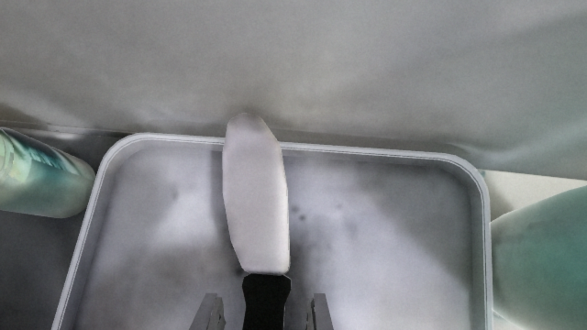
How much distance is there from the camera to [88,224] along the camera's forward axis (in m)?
0.153

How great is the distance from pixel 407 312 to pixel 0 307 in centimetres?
20.4

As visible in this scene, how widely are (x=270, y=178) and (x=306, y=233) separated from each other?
0.126 ft

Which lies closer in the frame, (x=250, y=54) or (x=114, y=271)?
(x=250, y=54)

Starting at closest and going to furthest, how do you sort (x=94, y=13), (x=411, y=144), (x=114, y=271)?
(x=94, y=13) → (x=114, y=271) → (x=411, y=144)

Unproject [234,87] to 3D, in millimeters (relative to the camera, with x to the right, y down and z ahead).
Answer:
(-23, -30, 135)

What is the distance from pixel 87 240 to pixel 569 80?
18.9 cm

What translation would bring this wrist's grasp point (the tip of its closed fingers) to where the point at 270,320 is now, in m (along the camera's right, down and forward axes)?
(0.002, 0.004, 0.002)

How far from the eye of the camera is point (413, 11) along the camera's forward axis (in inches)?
3.32

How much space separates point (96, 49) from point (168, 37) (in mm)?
31

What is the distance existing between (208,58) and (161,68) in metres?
0.022

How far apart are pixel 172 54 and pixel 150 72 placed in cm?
2.0

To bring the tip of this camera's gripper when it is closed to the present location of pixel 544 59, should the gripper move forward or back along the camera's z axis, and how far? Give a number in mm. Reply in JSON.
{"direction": "back", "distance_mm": 38}

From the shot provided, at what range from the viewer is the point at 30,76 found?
5.74 inches

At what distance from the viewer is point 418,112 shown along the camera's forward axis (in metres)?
0.140

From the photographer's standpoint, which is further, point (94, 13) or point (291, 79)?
point (291, 79)

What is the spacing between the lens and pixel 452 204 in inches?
6.38

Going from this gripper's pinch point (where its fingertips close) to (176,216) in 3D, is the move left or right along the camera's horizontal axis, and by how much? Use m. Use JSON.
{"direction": "left", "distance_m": 0.044}

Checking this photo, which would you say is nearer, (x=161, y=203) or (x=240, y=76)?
(x=240, y=76)

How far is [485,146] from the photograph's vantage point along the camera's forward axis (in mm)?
169

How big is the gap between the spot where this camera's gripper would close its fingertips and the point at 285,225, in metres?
0.034

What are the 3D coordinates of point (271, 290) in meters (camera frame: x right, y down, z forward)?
(-0.009, 0.050, 0.140)

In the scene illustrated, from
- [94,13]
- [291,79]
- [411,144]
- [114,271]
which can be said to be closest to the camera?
[94,13]

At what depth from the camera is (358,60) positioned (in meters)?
0.108

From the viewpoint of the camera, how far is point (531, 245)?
0.404ft

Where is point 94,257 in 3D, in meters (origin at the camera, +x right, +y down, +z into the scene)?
(-0.089, 0.041, 0.157)

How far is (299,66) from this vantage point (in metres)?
0.115
